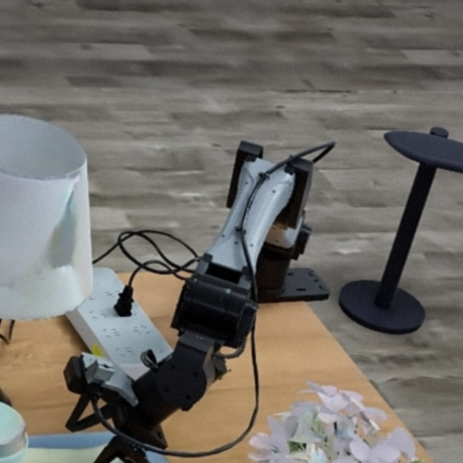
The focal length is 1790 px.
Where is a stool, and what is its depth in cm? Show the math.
Pixel: (454, 159)
Endpoints: (381, 332), (439, 127)
Span in the image = sqrt((439 - 381)^2 + (332 - 127)^2) = 213 px
Physical span: about 48.0 cm
Depth = focal length * physical span / span in the image = 1790 * 48.0 / 213 = 403.4 cm
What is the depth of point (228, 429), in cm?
226.6
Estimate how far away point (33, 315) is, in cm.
202.3
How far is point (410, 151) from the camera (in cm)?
371.6
